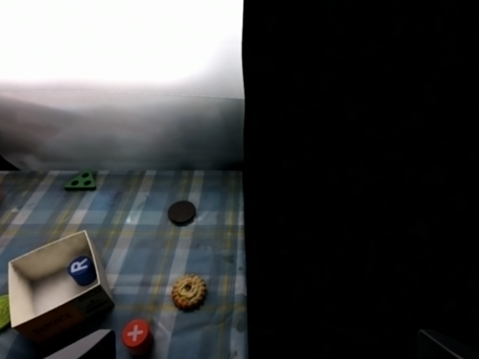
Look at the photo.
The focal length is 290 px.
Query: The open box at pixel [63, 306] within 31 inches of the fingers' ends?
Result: yes
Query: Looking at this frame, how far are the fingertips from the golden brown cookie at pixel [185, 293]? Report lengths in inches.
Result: 12.6 inches
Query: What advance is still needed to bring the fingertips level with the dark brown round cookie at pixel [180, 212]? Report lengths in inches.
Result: 15.2 inches
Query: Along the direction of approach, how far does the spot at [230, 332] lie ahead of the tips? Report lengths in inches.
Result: 10.1 inches
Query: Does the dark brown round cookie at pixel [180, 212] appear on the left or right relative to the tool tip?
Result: left
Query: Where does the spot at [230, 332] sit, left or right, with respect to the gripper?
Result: left
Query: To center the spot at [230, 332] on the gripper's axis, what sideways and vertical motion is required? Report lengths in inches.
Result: left 1.1 inches; down 6.2 inches
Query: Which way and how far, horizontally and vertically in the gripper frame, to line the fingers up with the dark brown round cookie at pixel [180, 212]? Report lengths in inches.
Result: left 4.6 inches; down 1.6 inches
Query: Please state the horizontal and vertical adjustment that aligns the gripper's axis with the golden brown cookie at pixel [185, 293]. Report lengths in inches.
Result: left 3.4 inches; down 4.9 inches
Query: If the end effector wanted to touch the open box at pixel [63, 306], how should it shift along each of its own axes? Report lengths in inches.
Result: left 8.3 inches; down 4.4 inches; forward 9.1 inches
